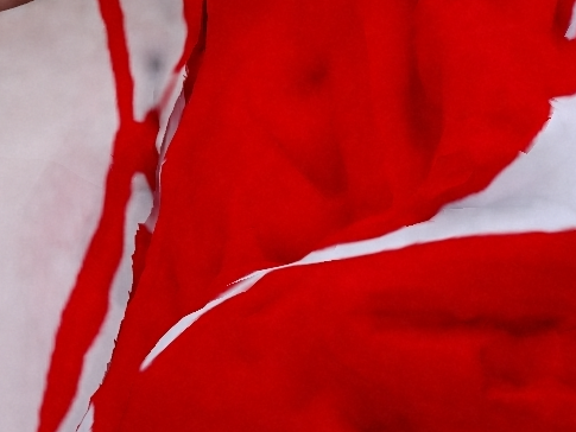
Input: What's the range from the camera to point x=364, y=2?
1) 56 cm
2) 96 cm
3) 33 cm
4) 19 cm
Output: 1
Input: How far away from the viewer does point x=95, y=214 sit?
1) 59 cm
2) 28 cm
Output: 1
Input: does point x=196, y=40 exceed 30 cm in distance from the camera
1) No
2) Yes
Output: 2
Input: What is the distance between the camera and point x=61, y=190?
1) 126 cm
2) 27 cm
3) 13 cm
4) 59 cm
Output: 4
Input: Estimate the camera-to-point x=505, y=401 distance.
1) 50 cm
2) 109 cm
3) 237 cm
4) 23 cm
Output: 1
